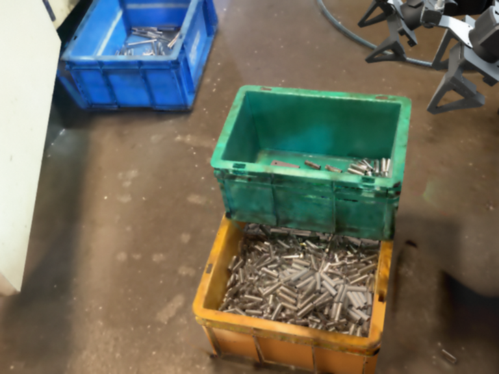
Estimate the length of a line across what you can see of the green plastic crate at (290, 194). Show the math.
True size ≈ 30.9 cm
Edge pixels: (215, 148), (404, 169)
Size in pixels = √((404 - 215)² + (169 - 148)²) = 190 px
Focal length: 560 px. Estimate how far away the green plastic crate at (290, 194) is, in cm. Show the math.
Distance = focal length × true size / size in pixels = 560 × 30.9 / 190 = 91.1 cm
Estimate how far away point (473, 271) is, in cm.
110.5
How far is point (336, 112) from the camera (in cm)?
102.0
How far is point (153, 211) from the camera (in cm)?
130.3
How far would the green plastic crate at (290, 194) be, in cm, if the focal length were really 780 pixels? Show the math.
Distance = focal length × true size / size in pixels = 780 × 30.9 / 190 = 126.9 cm
